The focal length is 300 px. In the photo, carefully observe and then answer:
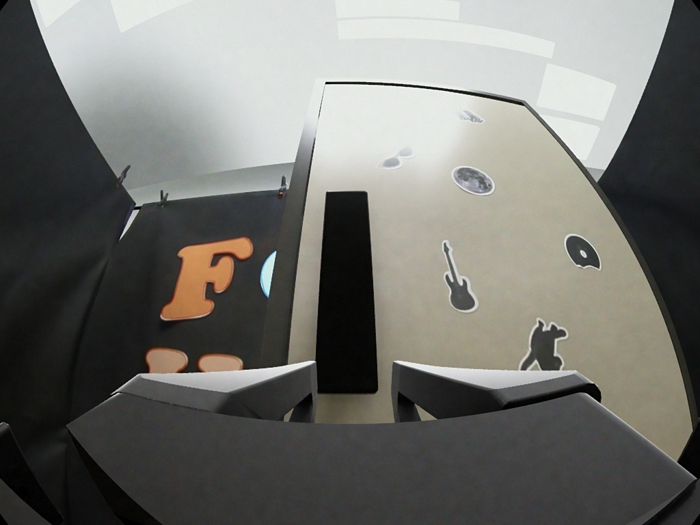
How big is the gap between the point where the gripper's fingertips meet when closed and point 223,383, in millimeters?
74

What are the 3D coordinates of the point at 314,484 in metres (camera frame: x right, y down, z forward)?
(-0.003, 0.021, 0.022)

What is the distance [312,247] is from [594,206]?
33.4 centimetres

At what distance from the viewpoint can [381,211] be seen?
24.8 centimetres

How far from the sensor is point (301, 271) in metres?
0.212

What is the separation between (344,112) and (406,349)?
316 mm

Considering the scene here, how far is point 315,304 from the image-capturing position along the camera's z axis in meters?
0.196

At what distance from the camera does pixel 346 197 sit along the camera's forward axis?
207mm

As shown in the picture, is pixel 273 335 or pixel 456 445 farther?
pixel 273 335

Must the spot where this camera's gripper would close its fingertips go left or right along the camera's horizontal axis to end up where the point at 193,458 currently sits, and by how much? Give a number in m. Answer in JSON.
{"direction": "left", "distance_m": 0.018}

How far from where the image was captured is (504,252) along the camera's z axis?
0.225m

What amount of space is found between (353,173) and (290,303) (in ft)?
0.478

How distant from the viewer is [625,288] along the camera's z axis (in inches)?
7.97

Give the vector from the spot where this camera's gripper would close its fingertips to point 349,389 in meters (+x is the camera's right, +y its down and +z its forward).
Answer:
(-0.002, 0.016, 0.024)

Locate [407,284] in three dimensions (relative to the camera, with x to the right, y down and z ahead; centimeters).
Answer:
(4.1, 1.5, 20.6)

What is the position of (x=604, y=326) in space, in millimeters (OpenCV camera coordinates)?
(215, 54, 181)

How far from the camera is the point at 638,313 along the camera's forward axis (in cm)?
18.6

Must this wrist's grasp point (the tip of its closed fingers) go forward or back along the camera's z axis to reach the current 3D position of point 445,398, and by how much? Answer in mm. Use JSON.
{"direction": "back", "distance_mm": 56}

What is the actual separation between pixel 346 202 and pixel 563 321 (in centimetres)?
19.1

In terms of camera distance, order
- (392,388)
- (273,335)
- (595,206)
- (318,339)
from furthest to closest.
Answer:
1. (595,206)
2. (273,335)
3. (318,339)
4. (392,388)

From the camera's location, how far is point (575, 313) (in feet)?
0.623

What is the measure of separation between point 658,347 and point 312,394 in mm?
316

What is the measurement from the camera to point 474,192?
10.56 inches

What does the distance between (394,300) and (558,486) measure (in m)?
0.183

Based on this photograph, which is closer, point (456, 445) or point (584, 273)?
point (456, 445)

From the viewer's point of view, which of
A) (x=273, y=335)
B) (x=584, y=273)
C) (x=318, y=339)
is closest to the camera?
(x=318, y=339)

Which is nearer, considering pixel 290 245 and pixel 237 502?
pixel 237 502
